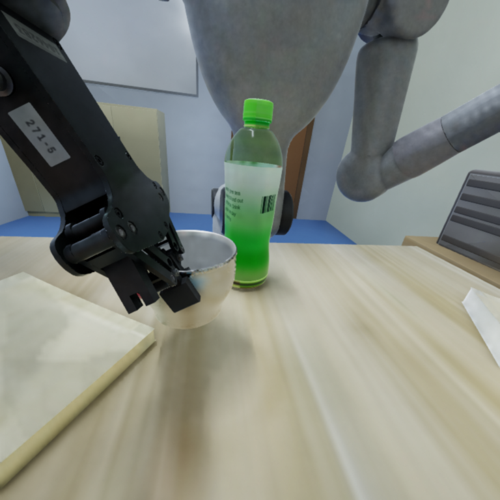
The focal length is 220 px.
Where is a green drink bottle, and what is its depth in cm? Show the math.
Pixel: (245, 214)
Opposite edges: (253, 120), (253, 288)
Span in the image = 288 - 120 = 168 px
Real span ≈ 18.9 cm
Depth = focal length · real span / span in the image = 220 · 18.9 / 168 = 24.8 cm
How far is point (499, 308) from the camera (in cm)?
26.4
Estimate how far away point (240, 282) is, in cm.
28.3
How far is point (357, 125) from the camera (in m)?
0.476
